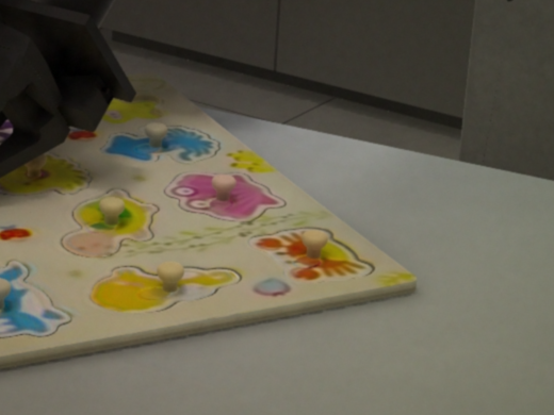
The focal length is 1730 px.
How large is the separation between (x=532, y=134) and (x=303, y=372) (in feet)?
1.156

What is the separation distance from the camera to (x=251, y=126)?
972 millimetres

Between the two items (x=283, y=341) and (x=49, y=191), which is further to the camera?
(x=49, y=191)

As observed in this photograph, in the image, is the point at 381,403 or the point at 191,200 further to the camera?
the point at 191,200

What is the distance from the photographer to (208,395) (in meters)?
0.683

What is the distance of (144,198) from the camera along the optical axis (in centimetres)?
84.6

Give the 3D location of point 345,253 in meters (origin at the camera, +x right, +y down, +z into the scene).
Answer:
(0.032, 0.021, 0.802)

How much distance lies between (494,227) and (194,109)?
0.197m

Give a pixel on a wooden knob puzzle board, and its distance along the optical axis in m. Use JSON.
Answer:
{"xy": [12, 231], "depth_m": 0.801}

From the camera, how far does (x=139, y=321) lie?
28.47 inches

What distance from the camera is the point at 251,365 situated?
27.87 inches

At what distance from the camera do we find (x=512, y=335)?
0.748 meters

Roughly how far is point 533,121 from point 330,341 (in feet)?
1.050

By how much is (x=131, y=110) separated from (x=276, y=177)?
12.2 centimetres

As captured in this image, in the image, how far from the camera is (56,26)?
809mm

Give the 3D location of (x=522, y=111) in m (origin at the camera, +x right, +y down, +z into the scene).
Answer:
(0.143, -0.056, 1.008)

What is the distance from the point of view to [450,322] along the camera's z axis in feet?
2.480

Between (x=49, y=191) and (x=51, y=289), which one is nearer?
(x=51, y=289)
